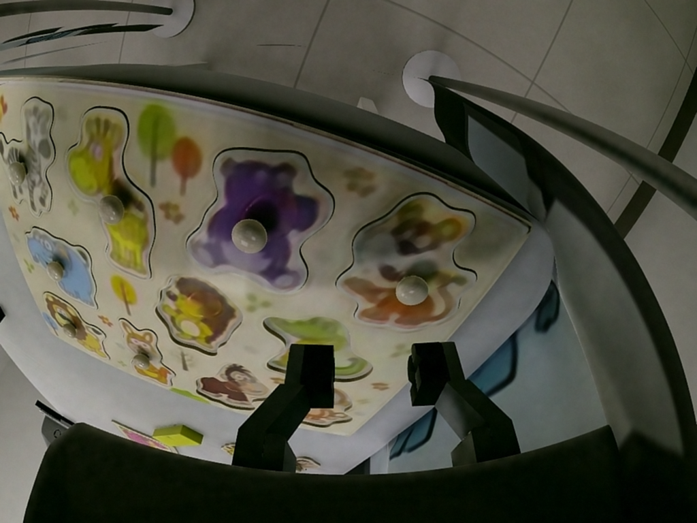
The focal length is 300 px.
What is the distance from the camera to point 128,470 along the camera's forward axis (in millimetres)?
49

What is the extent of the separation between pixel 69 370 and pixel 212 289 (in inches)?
11.97

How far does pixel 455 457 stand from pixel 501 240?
0.274 feet

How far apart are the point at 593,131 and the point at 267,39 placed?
30.42 inches

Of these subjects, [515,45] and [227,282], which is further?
[515,45]

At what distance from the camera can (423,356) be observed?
0.093 metres

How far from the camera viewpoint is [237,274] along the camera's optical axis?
0.127 m

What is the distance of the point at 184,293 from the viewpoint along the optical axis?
139 mm

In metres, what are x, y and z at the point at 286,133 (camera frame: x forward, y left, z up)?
(0.091, 0.020, 0.041)

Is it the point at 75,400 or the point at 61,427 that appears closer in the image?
the point at 75,400

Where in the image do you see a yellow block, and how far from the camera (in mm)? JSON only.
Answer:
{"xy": [187, 436], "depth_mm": 263}

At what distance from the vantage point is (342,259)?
120 mm

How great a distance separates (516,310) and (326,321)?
0.101 m

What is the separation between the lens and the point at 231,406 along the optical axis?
21.3 centimetres

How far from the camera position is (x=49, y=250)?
120 mm

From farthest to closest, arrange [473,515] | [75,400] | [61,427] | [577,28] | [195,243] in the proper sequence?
1. [577,28]
2. [61,427]
3. [75,400]
4. [195,243]
5. [473,515]

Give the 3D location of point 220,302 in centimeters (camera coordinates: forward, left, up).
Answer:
(14.2, 6.4, -2.0)

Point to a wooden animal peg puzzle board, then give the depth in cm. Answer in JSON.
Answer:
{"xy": [176, 137], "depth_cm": 9.0}

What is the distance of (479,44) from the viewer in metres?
0.611
